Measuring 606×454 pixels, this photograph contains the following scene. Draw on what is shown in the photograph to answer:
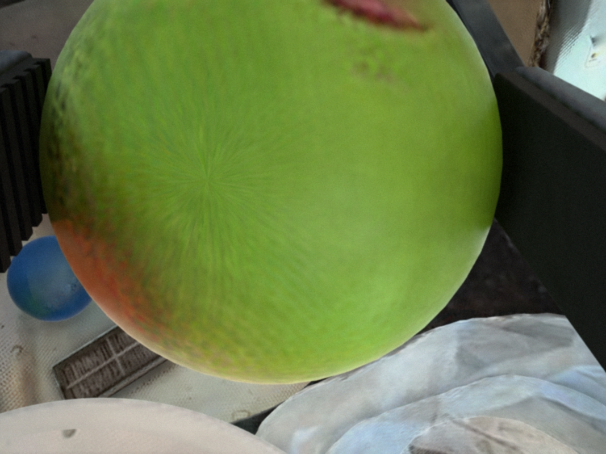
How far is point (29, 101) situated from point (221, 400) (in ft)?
1.424

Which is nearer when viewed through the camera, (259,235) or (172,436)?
(259,235)

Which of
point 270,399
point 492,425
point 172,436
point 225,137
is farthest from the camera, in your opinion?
point 270,399

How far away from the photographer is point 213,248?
0.233ft

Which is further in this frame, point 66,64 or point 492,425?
point 492,425

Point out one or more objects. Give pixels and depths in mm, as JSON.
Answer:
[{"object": "green sphere", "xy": [210, 239], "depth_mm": 71}]

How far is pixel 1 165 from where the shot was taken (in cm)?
7.8

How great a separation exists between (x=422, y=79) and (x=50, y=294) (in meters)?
0.472

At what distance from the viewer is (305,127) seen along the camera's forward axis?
0.068 m

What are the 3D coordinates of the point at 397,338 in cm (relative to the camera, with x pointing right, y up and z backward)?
(1.3, -1.5, -8.7)

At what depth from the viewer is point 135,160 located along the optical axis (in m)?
0.071

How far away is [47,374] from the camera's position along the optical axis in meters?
0.527

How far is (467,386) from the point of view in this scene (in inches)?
10.30

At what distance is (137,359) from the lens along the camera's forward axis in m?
0.509

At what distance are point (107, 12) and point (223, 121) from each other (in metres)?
0.024

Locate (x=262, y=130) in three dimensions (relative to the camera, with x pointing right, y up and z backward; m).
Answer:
(-0.004, 0.010, -0.068)

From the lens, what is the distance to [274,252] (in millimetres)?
71
